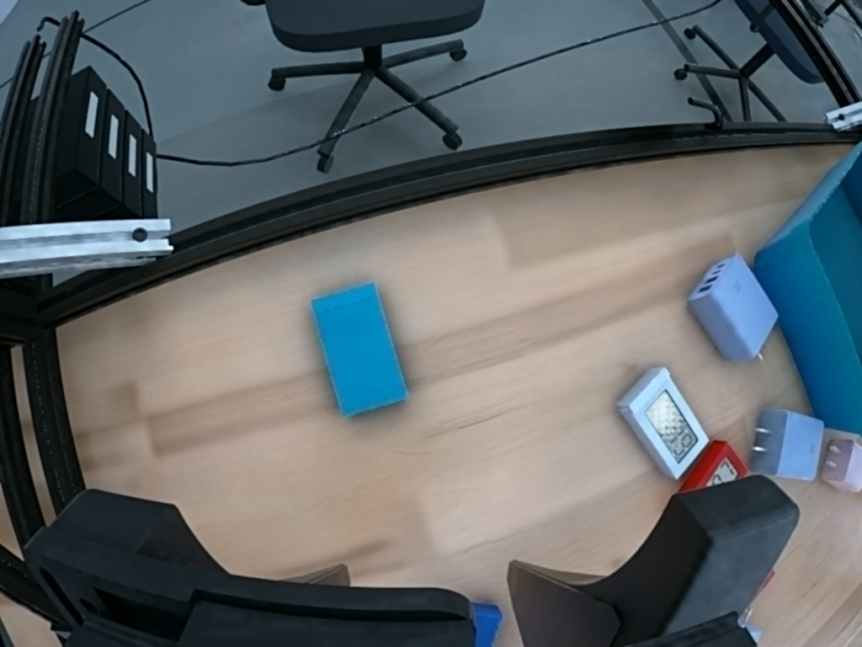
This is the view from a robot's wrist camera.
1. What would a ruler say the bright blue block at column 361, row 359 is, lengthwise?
6.0 centimetres
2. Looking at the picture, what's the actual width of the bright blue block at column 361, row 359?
3.4 centimetres
